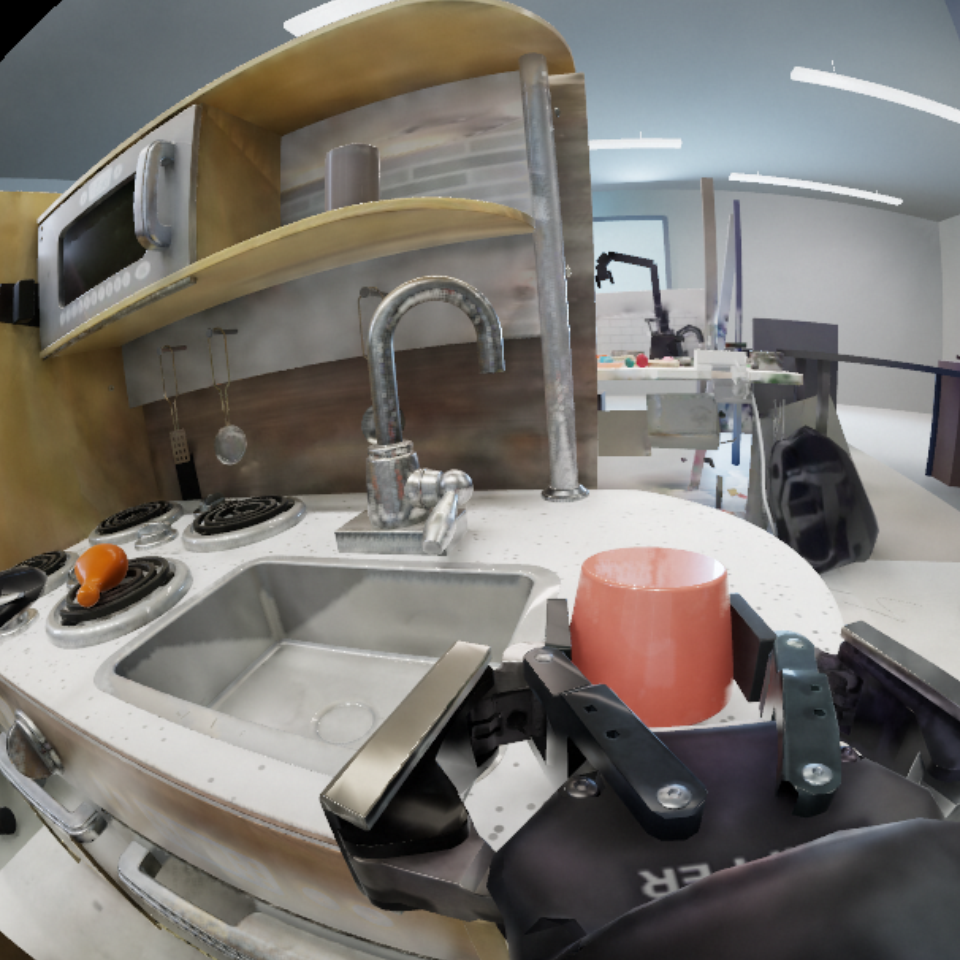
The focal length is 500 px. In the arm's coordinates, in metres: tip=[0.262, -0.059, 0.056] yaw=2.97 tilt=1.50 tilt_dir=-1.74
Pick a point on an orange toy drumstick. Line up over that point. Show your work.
Orange toy drumstick: at (100, 560)
Where the gripper would land: (636, 708)
Offset right in the image: about -0.355 m
Offset up in the image: about 0.081 m
Image right, in the arm's axes = (cos(yaw), sin(yaw)) = (cos(2.97), sin(2.97)) = (-0.985, 0.171)
Image up, in the arm's axes = (-sin(yaw), cos(yaw)) = (-0.171, -0.985)
Move = offset right * image right + offset up * image up = -0.355 * (-0.985, 0.171) + 0.081 * (-0.171, -0.985) = (0.336, -0.140) m
Target = tip + move = (0.262, -0.059) + (0.336, -0.140) = (0.598, -0.199) m
Length of the move = sqrt(0.336^2 + (-0.140)^2) = 0.364 m
Lined up already (within 0.02 m)? 0.364 >= 0.02, so no
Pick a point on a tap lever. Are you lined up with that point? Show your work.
Tap lever: at (438, 487)
Where the gripper would land: (636, 708)
Offset right in the image: about -0.110 m
Offset up in the image: about 0.181 m
Image right, in the arm's axes = (cos(yaw), sin(yaw)) = (cos(2.97), sin(2.97)) = (-0.985, 0.171)
Image up, in the arm's axes = (-sin(yaw), cos(yaw)) = (-0.171, -0.985)
Move = offset right * image right + offset up * image up = -0.110 * (-0.985, 0.171) + 0.181 * (-0.171, -0.985) = (0.077, -0.197) m
Target = tip + move = (0.262, -0.059) + (0.077, -0.197) = (0.339, -0.256) m
Length of the move = sqrt(0.077^2 + (-0.197)^2) = 0.212 m
Lined up (within 0.02 m)? 0.212 >= 0.02, so no
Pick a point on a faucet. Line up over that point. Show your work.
Faucet: at (395, 308)
Where the gripper would land: (636, 708)
Offset right in the image: about -0.131 m
Offset up in the image: about 0.190 m
Image right, in the arm's axes = (cos(yaw), sin(yaw)) = (cos(2.97), sin(2.97)) = (-0.985, 0.171)
Image up, in the arm's axes = (-sin(yaw), cos(yaw)) = (-0.171, -0.985)
Move = offset right * image right + offset up * image up = -0.131 * (-0.985, 0.171) + 0.190 * (-0.171, -0.985) = (0.097, -0.210) m
Target = tip + move = (0.262, -0.059) + (0.097, -0.210) = (0.359, -0.269) m
Length of the move = sqrt(0.097^2 + (-0.210)^2) = 0.231 m
Lined up already (within 0.02 m)? 0.231 >= 0.02, so no
